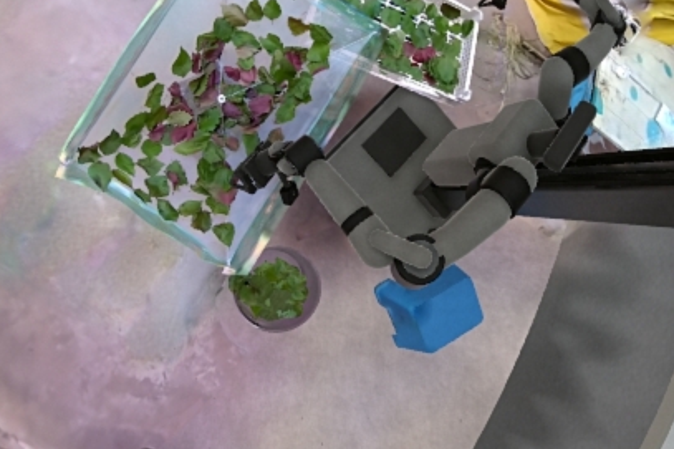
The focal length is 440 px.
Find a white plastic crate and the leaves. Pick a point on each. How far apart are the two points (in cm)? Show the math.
White plastic crate: pixel (446, 96), depth ≈ 144.5 cm
Leaves: pixel (272, 292), depth ≈ 143.1 cm
Difference across the image ≈ 89.2 cm
Depth difference = 144.5 - 143.1 = 1.4 cm
Straight-line distance = sqrt(difference across the image^2 + depth difference^2) = sqrt(89.2^2 + 1.4^2) = 89.2 cm
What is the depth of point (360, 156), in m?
1.44
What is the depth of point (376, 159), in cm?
144.2
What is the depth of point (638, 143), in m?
1.27
